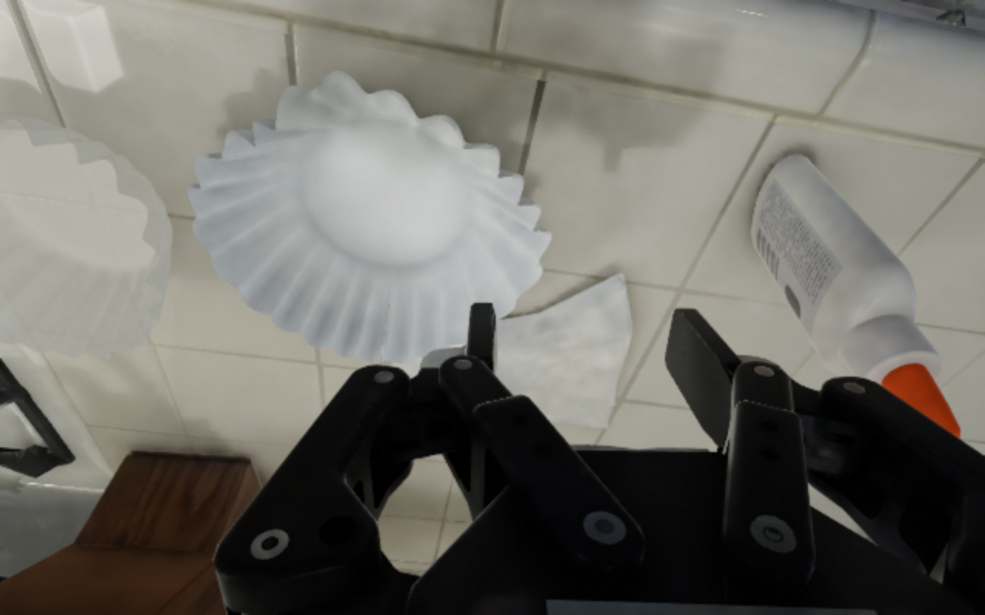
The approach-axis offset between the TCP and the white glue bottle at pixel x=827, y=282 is 39 millimeters.
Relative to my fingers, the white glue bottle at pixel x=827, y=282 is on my right.
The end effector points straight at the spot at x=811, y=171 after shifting 117 millimeters to the right and 36 millimeters up.
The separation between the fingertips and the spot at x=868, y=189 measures 201 millimeters.
